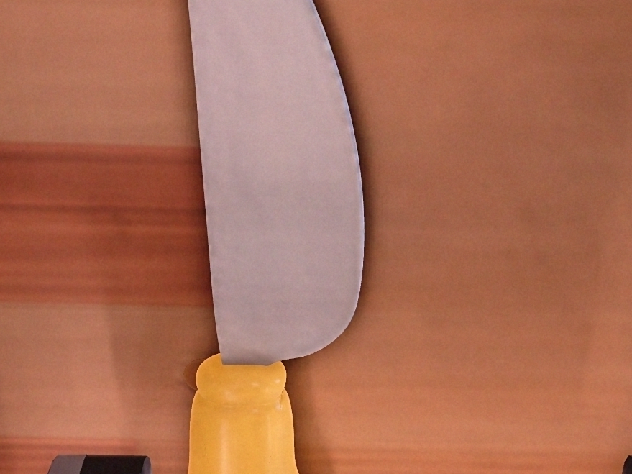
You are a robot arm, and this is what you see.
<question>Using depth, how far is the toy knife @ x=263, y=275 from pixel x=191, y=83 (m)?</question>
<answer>0.03 m.</answer>
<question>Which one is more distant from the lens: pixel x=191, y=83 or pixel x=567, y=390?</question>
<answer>Pixel x=567, y=390.</answer>
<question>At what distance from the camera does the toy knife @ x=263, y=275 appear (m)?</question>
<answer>0.14 m.</answer>
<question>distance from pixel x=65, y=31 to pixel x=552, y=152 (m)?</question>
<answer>0.08 m.</answer>
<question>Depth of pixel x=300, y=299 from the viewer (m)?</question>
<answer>0.14 m.</answer>
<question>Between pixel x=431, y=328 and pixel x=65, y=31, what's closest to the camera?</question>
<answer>Pixel x=65, y=31.</answer>
